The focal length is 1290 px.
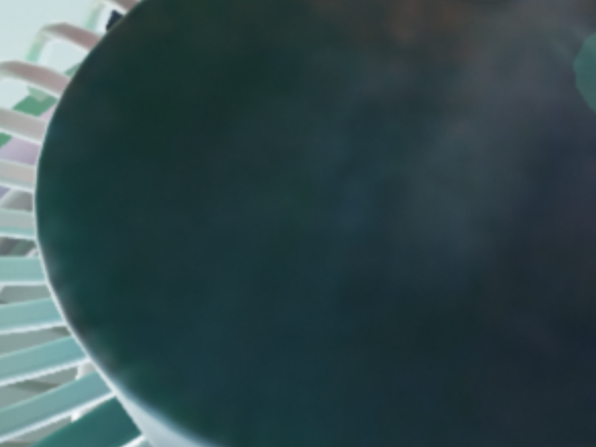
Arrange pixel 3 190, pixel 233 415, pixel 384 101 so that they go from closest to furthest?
1. pixel 233 415
2. pixel 384 101
3. pixel 3 190

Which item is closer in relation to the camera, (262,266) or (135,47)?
(262,266)

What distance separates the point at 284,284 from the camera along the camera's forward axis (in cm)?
11.3

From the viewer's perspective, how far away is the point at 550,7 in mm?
133

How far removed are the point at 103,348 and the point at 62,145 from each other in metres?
0.024

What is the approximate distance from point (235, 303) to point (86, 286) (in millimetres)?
13

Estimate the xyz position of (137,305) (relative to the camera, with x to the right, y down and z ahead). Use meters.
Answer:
(-0.014, 0.007, 0.113)

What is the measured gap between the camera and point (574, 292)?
110 mm

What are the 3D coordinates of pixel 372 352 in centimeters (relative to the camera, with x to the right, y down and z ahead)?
(0.6, 1.1, 10.8)

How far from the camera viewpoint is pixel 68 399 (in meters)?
0.130

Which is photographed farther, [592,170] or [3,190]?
[3,190]

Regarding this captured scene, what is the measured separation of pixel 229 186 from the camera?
0.396ft

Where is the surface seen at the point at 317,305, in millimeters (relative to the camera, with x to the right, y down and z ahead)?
(2, 7, 111)

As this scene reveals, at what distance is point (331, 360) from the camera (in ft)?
0.354

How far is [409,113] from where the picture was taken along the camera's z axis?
0.409ft

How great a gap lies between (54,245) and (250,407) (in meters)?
0.026

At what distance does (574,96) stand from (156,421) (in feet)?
0.167

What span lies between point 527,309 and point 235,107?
3.7cm

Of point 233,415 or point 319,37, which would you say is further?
point 319,37

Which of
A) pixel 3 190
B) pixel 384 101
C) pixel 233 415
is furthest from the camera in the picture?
pixel 3 190

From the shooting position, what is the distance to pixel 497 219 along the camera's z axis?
11.5cm

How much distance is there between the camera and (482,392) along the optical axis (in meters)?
0.105
